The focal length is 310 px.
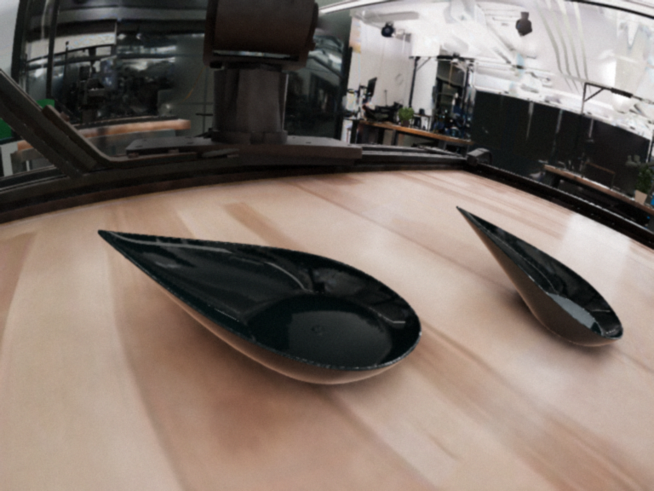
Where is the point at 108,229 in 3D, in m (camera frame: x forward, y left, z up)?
(0.131, 0.114, 0.008)

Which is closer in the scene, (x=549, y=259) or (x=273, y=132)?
(x=549, y=259)

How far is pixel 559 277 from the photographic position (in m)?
0.12

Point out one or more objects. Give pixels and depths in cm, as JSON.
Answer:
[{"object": "black drop-shaped mini plate", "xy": [247, 292], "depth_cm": 9.3}]

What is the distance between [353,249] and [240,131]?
0.14m

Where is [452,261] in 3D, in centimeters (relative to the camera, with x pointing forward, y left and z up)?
(14.3, -6.2, -0.8)

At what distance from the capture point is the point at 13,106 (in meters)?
0.10

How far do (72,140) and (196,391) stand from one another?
0.18 metres

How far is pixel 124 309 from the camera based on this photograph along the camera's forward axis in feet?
0.27

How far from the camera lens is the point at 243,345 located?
6.2cm

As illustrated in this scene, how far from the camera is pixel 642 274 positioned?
16.3cm

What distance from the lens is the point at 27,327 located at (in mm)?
62

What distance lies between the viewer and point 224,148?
21.0cm

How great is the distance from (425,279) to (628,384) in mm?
98

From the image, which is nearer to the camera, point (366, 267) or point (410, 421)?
point (410, 421)

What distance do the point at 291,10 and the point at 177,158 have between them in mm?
130

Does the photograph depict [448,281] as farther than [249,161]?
No

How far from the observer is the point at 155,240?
82 mm
